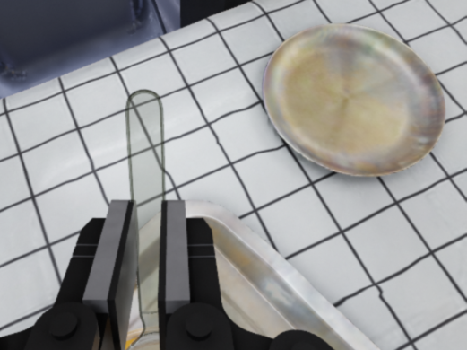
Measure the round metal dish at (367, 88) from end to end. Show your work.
Physical size ~ 13.7 cm
Edge pixels: (269, 57), (437, 141)
Size in pixels = sqrt((437 - 269)**2 + (141 - 57)**2) = 188 px
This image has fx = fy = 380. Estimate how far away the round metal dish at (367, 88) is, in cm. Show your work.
Depth = focal length * physical size / size in pixels = 380 * 13.7 / 188 = 27.7 cm
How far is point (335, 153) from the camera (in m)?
0.28
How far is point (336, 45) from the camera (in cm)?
31.7
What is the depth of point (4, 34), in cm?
42.2
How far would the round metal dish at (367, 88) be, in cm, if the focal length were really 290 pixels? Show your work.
Depth = focal length * physical size / size in pixels = 290 * 13.7 / 188 = 21.1 cm
